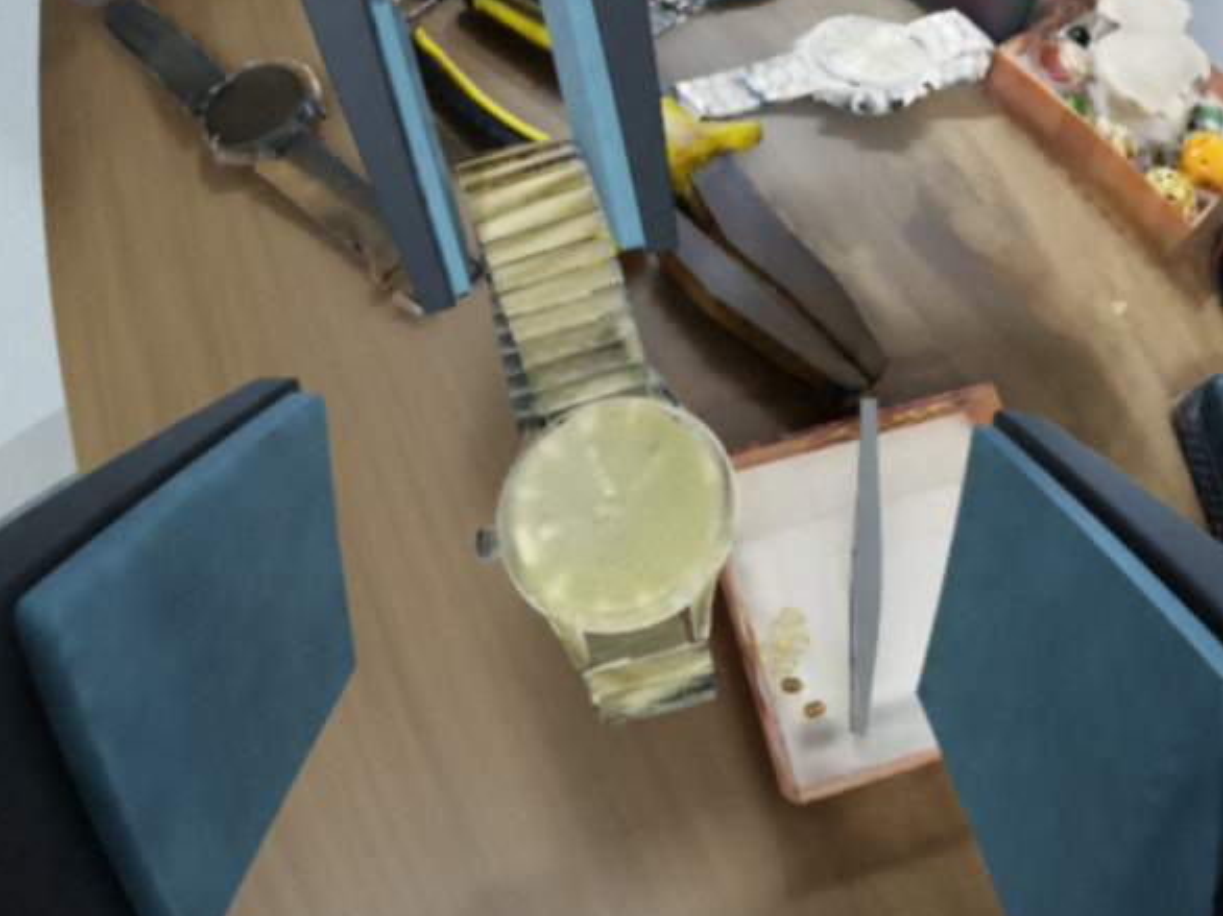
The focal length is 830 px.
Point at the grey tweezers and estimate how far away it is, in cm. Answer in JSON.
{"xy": [858, 631], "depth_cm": 19.8}
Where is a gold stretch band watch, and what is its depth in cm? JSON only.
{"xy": [652, 545], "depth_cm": 11.4}
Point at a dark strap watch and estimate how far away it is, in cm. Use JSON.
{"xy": [255, 132], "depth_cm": 24.6}
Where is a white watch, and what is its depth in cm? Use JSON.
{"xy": [837, 67], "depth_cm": 24.5}
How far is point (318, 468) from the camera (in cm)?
6.7
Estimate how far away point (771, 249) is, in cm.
22.4
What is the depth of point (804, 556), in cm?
21.5
